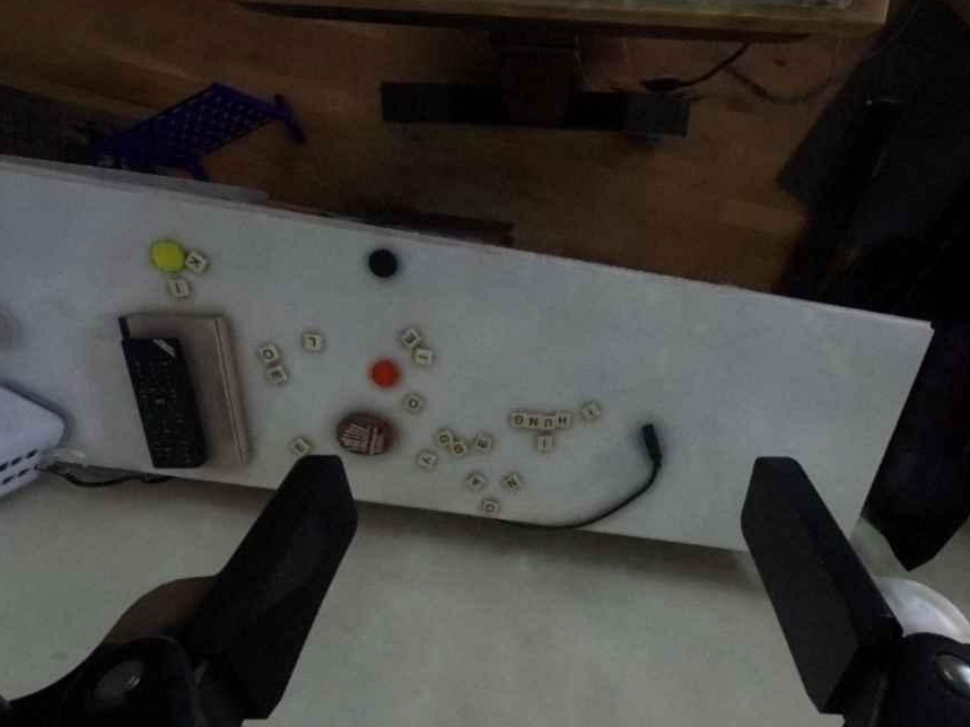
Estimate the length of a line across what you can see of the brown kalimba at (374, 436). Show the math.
Actual size ~ 7.4 cm
Edge pixels: (336, 427), (395, 441)
Size in the image = sqrt((395 - 336)**2 + (441 - 427)**2) = 61 px
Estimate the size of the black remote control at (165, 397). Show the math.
Actual size ~ 16.2 cm
Edge pixels: (150, 336), (184, 468)
Size in the image = sqrt((184 - 150)**2 + (468 - 336)**2) = 136 px
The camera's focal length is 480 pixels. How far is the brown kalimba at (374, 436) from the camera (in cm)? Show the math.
Depth = focal length * actual size / size in the image = 480 * 7.4 / 61 = 58.2 cm
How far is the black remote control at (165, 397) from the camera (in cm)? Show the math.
Depth = focal length * actual size / size in the image = 480 * 16.2 / 136 = 57.2 cm
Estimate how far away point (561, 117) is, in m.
0.90
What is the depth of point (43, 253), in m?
0.55
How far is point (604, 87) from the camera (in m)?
1.06
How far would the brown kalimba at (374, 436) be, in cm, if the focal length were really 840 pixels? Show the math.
Depth = focal length * actual size / size in the image = 840 * 7.4 / 61 = 101.9 cm
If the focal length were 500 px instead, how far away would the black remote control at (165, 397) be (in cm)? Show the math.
Depth = focal length * actual size / size in the image = 500 * 16.2 / 136 = 59.6 cm
